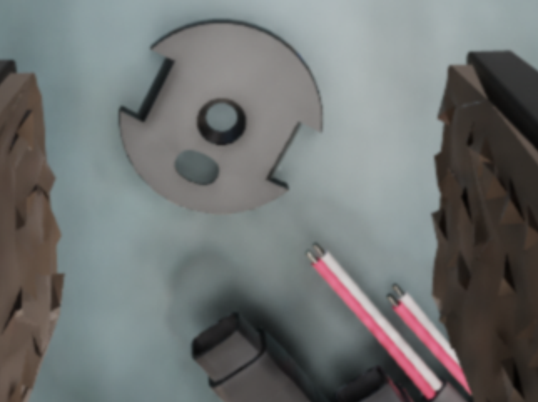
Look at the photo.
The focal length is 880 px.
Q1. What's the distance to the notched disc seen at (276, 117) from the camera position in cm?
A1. 10.6 cm

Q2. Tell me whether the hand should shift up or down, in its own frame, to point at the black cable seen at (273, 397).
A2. down

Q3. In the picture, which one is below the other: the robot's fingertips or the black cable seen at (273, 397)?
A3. the black cable seen at (273, 397)

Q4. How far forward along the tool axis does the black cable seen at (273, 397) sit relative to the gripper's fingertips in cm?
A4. 1.9 cm

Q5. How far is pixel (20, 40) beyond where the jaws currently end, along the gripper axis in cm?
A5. 2.7 cm

